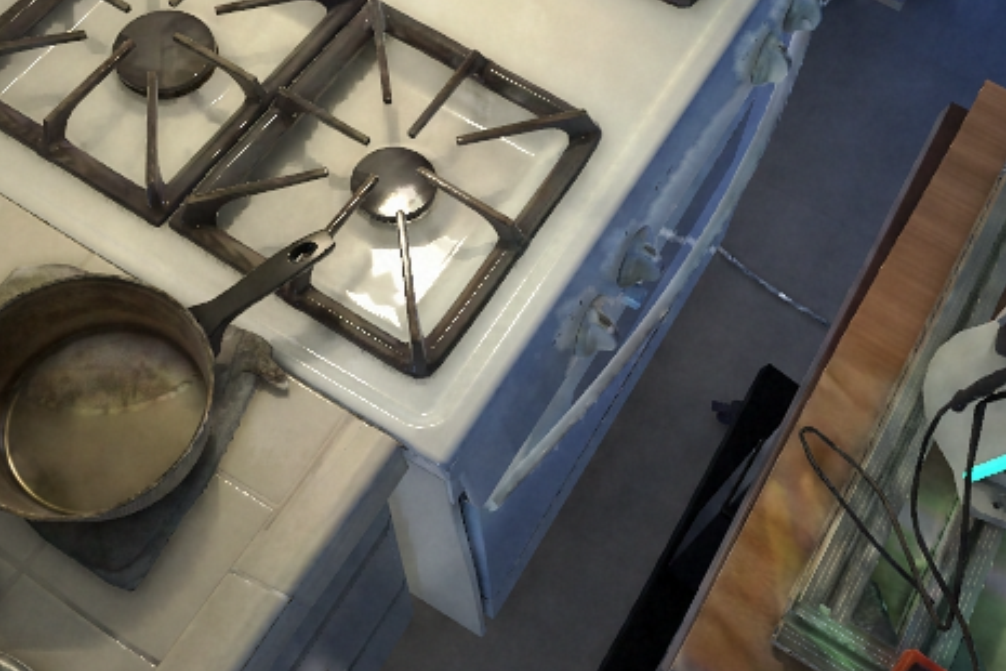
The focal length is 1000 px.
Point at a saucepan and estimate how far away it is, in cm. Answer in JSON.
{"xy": [120, 377], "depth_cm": 67.3}
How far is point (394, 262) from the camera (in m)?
0.771
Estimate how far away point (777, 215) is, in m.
1.857
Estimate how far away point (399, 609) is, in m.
1.213
